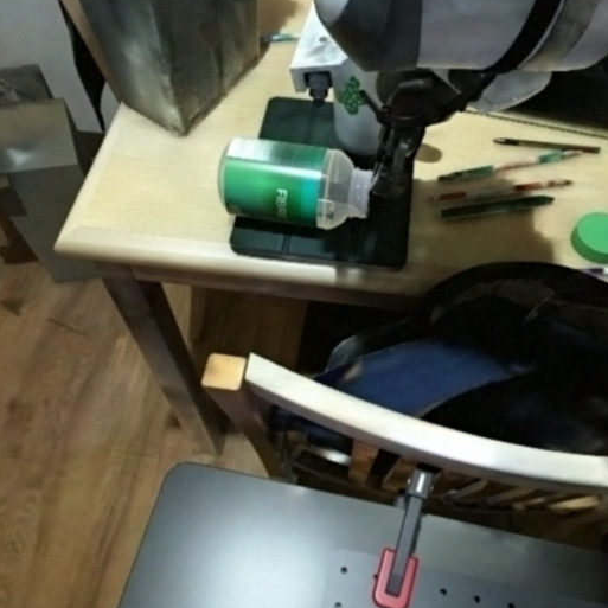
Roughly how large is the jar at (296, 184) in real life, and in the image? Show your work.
Actual span ≈ 15.3 cm
Opposite edges: (218, 173), (368, 194)
Span in pixels = √((368 - 218)² + (194 - 173)²) = 151 px
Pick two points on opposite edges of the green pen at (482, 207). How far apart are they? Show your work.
Actual span ≈ 13.9 cm
Opposite edges: (438, 214), (554, 198)
Span in pixels = √((554 - 438)² + (214 - 198)²) = 117 px
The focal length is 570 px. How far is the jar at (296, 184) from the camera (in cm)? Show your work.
Distance = focal length × actual span / span in pixels = 570 × 15.3 / 151 = 57.8 cm
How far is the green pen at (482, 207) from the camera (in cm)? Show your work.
Distance = focal length × actual span / span in pixels = 570 × 13.9 / 117 = 67.7 cm
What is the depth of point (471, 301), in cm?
51.7
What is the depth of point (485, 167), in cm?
68.2
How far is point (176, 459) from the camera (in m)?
1.299
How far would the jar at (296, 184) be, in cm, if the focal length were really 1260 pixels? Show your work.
Distance = focal length × actual span / span in pixels = 1260 × 15.3 / 151 = 127.7 cm
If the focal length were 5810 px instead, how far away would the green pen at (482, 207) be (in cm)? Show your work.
Distance = focal length × actual span / span in pixels = 5810 × 13.9 / 117 = 690.2 cm
